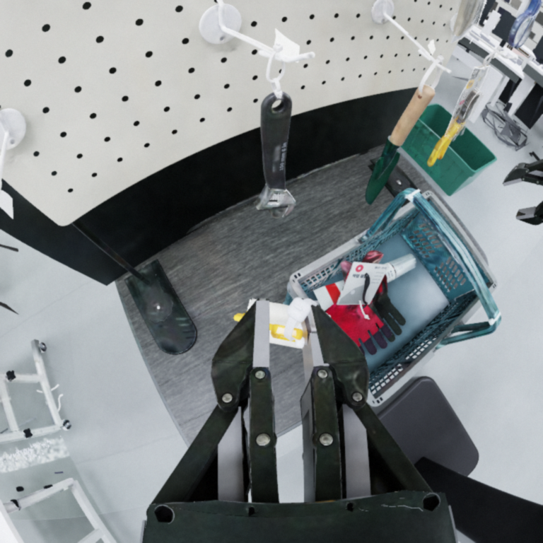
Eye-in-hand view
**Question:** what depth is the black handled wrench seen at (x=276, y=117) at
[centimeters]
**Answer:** About 16.4cm.

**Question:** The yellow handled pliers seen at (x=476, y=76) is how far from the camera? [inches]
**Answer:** About 8.9in.

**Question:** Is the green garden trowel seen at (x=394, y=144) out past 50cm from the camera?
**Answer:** No.

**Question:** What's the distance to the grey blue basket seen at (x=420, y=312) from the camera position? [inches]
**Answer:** About 18.4in.

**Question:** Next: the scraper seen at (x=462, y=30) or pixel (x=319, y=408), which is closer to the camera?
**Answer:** Pixel (x=319, y=408).

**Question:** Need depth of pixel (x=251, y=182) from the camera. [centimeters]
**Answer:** About 48.7cm.

